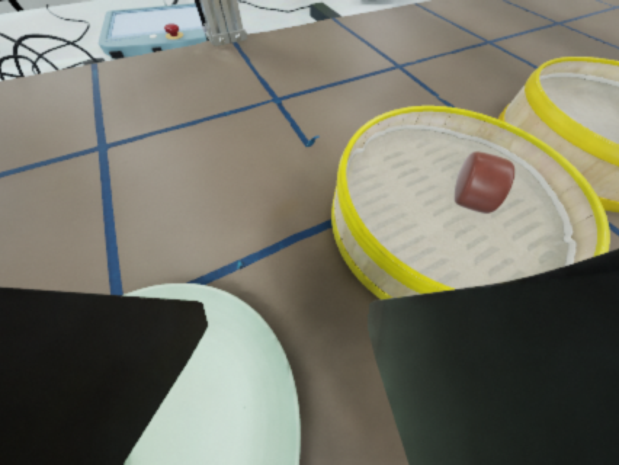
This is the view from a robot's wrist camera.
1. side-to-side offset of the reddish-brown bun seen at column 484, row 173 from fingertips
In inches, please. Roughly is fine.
6 in to the right
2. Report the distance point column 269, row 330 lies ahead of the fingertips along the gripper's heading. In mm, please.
approximately 60 mm
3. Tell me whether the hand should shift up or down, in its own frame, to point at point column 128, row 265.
down
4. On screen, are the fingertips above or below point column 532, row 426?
above
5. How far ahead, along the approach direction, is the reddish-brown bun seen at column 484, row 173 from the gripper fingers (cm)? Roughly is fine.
approximately 14 cm
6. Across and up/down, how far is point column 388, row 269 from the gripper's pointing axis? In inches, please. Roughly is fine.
2 in to the right / 1 in down
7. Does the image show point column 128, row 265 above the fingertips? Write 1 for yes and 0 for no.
1
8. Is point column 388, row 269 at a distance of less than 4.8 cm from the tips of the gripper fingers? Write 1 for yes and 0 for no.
0
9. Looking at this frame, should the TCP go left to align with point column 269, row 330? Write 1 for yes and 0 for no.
1
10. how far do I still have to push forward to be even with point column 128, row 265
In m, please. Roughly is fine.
approximately 0.13 m
